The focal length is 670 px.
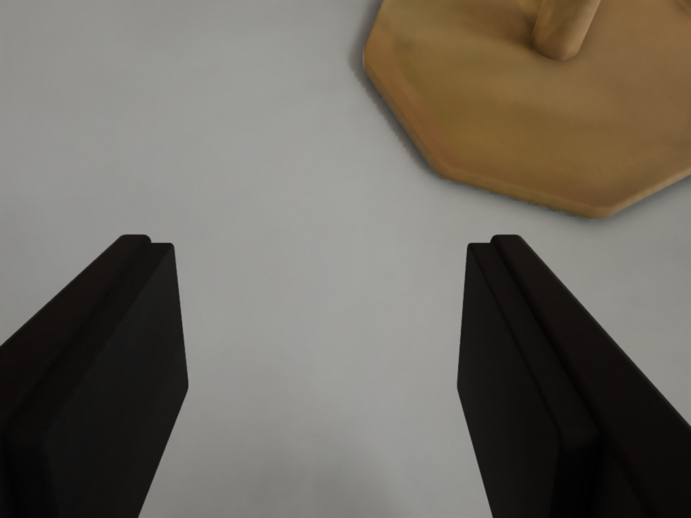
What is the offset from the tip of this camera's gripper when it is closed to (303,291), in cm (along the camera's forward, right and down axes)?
(15.8, -1.2, 0.4)

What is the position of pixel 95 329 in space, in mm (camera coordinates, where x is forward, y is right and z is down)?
(64, -24, 7)

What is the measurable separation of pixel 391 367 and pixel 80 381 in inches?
7.33

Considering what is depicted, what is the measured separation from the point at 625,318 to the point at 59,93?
0.817ft

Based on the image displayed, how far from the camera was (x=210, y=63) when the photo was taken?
0.969 ft

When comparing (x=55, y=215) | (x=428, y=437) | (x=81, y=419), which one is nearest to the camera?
(x=81, y=419)

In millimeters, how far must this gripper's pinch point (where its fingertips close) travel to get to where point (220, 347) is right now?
156

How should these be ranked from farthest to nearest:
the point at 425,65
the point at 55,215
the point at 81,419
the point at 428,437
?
the point at 425,65
the point at 55,215
the point at 428,437
the point at 81,419

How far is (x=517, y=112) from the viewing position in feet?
0.90

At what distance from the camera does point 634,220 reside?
0.26 metres

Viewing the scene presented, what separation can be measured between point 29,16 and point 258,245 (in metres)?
0.16

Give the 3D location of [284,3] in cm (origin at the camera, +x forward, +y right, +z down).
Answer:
(31.1, -2.9, -11.9)

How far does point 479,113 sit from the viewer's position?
273 millimetres

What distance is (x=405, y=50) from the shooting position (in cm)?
28.7

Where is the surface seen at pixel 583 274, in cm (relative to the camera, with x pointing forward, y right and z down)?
(25.2, 9.0, 0.6)

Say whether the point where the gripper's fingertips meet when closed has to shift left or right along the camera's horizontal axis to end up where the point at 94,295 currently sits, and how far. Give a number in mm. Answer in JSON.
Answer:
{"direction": "left", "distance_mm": 23}

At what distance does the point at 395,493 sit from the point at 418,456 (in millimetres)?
14

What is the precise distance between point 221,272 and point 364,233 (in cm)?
5.7

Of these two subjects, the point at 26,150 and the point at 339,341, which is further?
the point at 26,150

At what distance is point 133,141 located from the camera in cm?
27.7

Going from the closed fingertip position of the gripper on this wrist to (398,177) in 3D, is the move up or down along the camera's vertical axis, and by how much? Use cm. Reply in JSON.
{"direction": "up", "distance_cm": 4.1}

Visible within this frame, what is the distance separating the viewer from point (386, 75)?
0.28 m

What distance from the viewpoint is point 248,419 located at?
0.747 ft

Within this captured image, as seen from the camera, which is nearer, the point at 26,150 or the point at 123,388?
the point at 123,388

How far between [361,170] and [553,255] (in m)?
0.08

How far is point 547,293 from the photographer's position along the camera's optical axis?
2.73 inches
